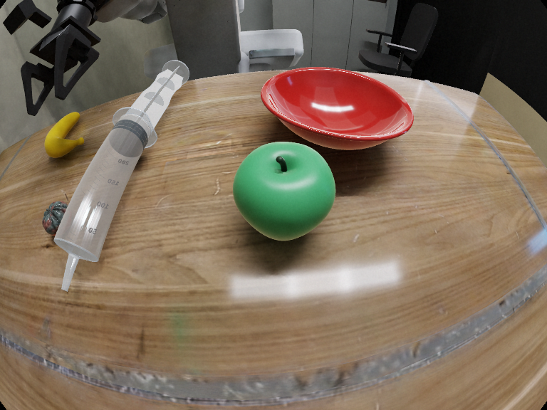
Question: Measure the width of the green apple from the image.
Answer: around 6.3 cm

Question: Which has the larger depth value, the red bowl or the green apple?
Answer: the red bowl

